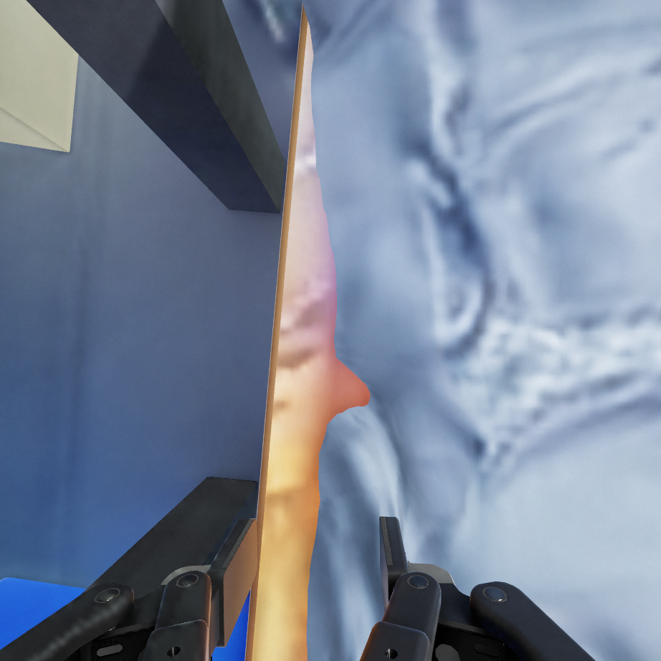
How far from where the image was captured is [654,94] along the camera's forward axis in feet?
0.487

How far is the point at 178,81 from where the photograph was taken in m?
0.484

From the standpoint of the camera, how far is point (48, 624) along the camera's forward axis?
8.9 cm

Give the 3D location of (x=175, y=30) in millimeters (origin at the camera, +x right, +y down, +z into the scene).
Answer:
(-158, -305, 407)

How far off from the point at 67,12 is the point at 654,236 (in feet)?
1.747

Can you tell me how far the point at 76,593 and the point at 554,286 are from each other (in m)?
1.267

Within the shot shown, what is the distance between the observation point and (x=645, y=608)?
143 millimetres

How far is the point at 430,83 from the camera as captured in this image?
0.153m

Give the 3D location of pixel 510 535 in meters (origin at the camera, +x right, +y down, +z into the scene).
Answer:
(0.072, 0.081, 0.147)

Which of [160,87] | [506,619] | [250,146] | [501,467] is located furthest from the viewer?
[250,146]

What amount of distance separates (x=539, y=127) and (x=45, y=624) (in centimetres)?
21.6

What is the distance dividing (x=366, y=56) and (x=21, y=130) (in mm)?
1120

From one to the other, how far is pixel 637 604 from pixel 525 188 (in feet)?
0.557

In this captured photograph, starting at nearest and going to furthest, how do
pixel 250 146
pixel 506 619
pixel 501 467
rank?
1. pixel 506 619
2. pixel 501 467
3. pixel 250 146

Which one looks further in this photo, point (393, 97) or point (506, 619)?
point (393, 97)

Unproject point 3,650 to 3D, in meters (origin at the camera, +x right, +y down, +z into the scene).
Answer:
(-0.069, 0.068, 0.082)

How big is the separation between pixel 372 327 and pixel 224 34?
0.572 metres

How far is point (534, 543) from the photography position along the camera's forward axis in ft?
0.481

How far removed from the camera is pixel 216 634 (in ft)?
0.352

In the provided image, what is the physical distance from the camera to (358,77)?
158 mm

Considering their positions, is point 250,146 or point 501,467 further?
point 250,146

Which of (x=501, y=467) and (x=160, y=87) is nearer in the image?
(x=501, y=467)

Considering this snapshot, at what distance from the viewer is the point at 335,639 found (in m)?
0.153
